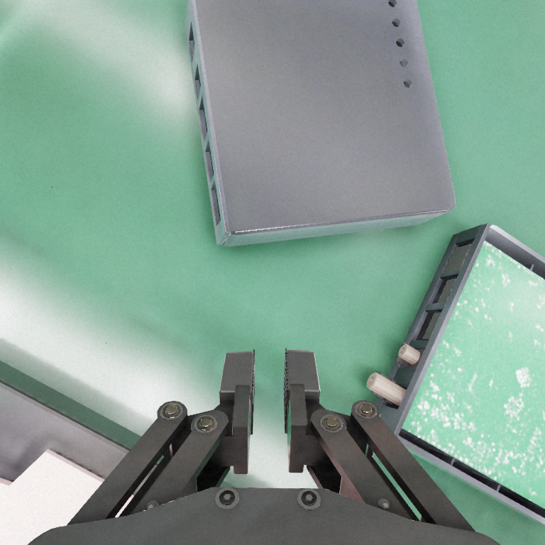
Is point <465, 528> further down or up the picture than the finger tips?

down

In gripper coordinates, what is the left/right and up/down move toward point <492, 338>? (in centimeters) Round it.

right: 10; down: 4

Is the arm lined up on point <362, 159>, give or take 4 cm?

nope

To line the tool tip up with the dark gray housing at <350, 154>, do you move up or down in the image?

up

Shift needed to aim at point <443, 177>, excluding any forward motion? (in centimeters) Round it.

right: 8; up: 3

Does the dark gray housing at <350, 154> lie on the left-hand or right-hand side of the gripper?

right

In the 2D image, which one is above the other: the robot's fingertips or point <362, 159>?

point <362, 159>

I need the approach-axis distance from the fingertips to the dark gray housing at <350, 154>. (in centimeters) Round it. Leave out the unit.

9

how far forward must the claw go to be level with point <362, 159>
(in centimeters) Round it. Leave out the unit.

9

